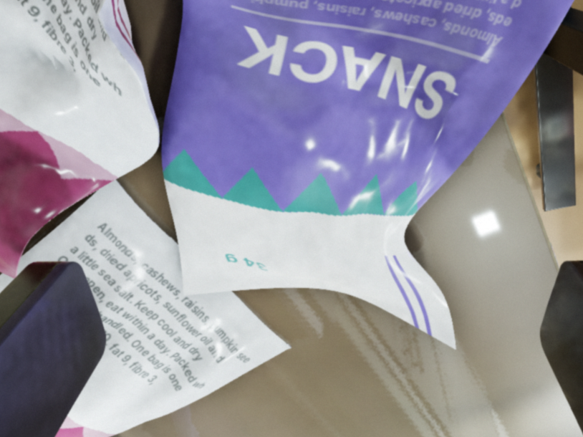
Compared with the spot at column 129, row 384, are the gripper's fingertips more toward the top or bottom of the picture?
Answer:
Top
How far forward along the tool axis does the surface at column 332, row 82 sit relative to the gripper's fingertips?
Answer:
6 millimeters
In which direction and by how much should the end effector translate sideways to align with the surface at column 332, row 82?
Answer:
Right 2 millimeters
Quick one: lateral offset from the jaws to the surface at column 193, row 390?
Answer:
Left 43 millimeters
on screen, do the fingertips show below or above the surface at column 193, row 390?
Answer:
Above
